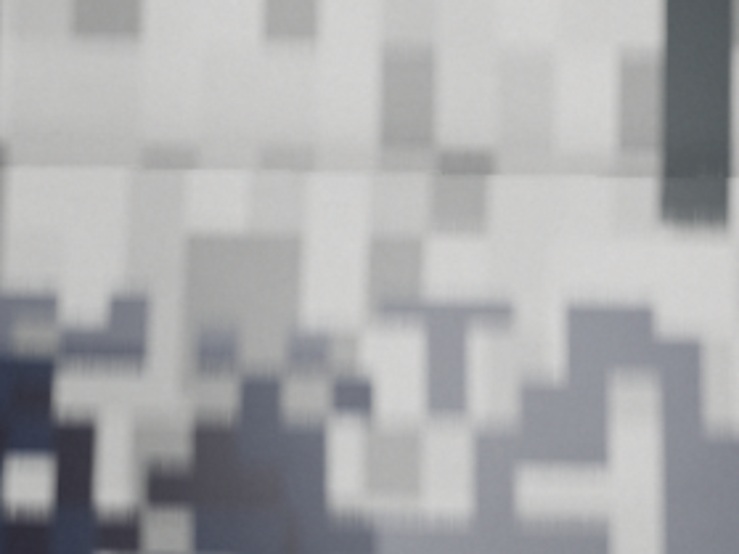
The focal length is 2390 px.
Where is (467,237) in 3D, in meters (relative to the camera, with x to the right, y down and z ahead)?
(0.006, -0.002, 0.143)

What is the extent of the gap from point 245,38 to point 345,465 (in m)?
0.027

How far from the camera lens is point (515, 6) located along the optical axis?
0.147 meters

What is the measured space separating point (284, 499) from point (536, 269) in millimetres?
20

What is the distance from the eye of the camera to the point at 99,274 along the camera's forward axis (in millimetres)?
142

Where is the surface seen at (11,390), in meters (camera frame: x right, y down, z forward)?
(-0.021, 0.007, 0.141)

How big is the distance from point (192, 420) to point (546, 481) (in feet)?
0.070

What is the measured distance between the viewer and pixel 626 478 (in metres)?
0.142

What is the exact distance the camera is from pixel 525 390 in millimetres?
142

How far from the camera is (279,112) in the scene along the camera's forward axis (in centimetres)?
14.6

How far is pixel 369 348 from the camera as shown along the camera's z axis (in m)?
0.142

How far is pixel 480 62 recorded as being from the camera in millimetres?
147

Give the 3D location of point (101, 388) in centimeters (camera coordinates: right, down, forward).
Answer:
(-1.6, 0.7, 14.1)

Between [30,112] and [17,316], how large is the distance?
0.043ft

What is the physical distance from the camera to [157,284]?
5.60 inches

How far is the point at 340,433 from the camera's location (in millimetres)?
142
